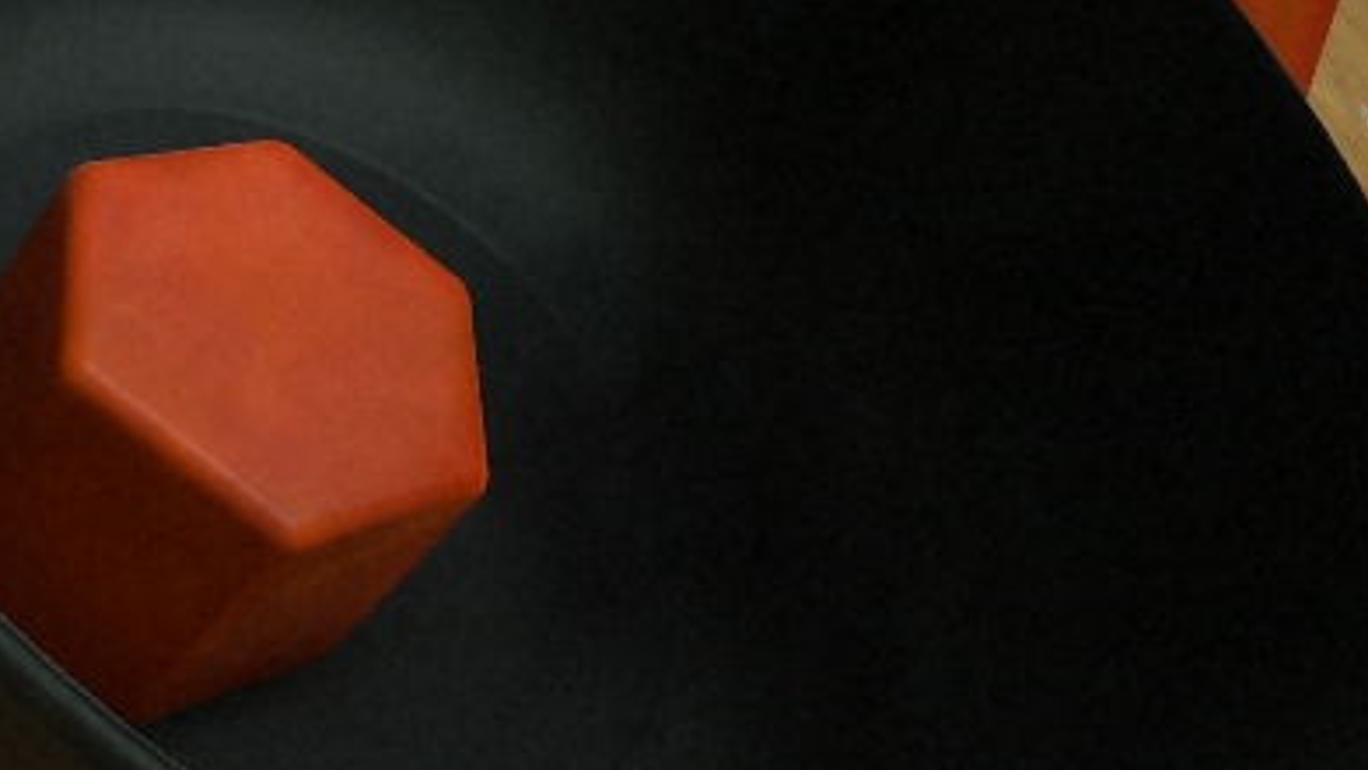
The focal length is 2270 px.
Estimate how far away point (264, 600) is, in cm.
16.6
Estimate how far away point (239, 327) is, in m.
0.169
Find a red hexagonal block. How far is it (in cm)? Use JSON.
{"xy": [260, 495], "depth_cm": 16.0}
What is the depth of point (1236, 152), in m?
0.232
